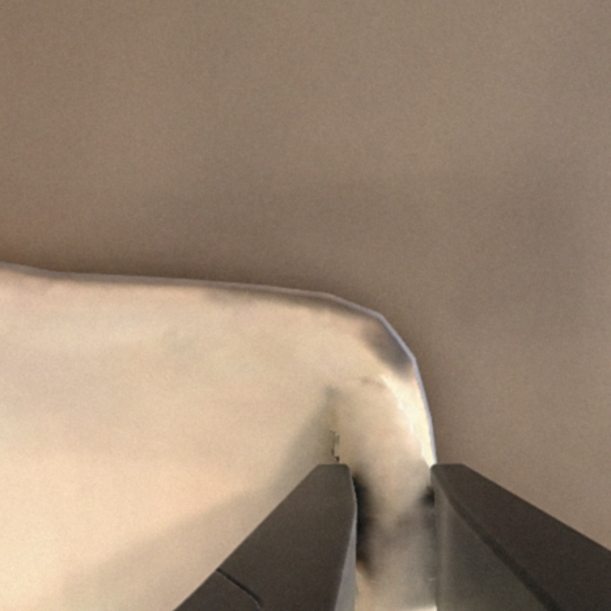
How far does the camera sit from the spot at x=565, y=510? Roughly is fine. 13 cm
So how far away from us is the spot at x=80, y=26 in this picture? Roughly is fine. 14 cm
The spot at x=580, y=584 or the spot at x=343, y=284, which one's closer? the spot at x=580, y=584
